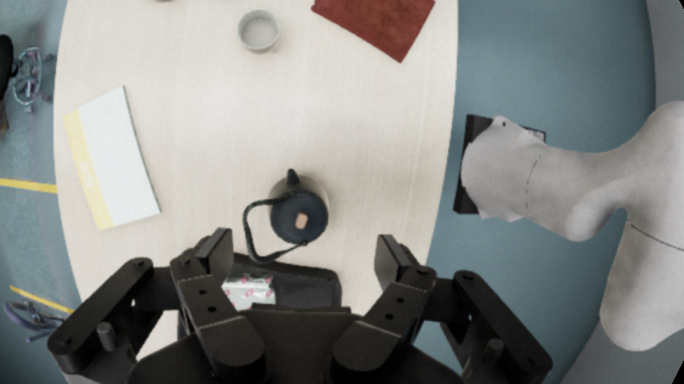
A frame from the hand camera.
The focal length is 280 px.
Question: Would the hand remain short of the black teapot at pixel (299, 219) following a 30 cm forward move along its axis? Return a boolean.
Answer: False

Question: How much does the wrist need to advance for the fingertips to be even with pixel (518, 191) (cm)? Round it.
Answer: 16

Question: Is pixel (518, 191) right of the gripper or left of it?
Answer: right

Question: How far up or down in the gripper frame must the TCP shift to be aligned with pixel (312, 68) (cm)? Round it. Count up as positive.
Answer: +14

Question: Is the black teapot at pixel (299, 219) on the gripper's right or left side?
Answer: left

Question: gripper to pixel (411, 167): go left or go right?
Answer: right

